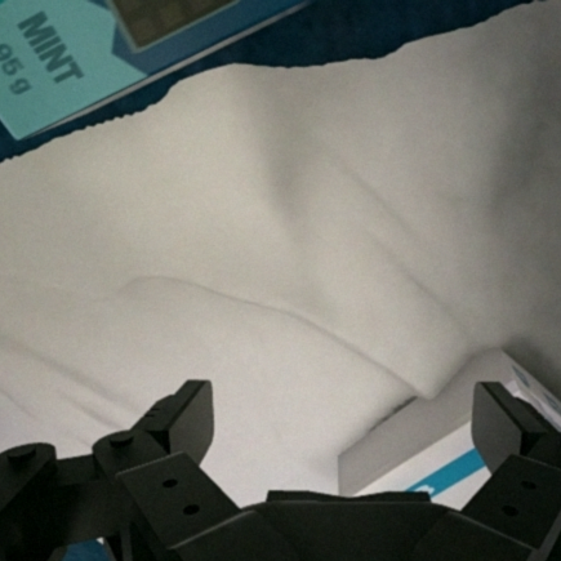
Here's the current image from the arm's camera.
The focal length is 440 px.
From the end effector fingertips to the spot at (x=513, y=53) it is fifteen centimetres.
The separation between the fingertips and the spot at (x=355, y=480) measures fifteen centimetres.
